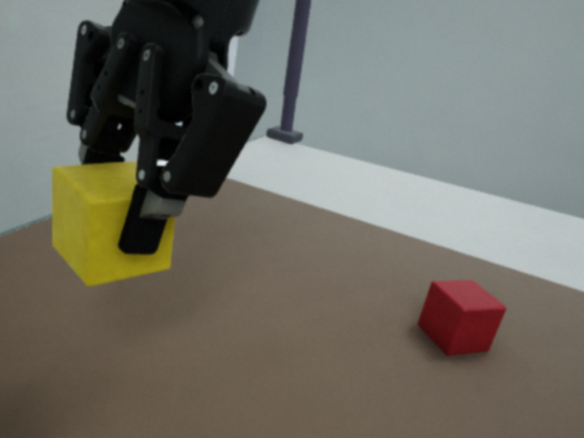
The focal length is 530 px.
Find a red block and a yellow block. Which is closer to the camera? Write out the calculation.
Red block: at (455, 318), depth ~ 45.8 cm
Yellow block: at (98, 209), depth ~ 26.0 cm
Depths: 26.0 < 45.8
Closer to the camera: yellow block
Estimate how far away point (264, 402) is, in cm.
37.5
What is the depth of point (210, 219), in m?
0.641
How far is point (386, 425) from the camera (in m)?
0.377
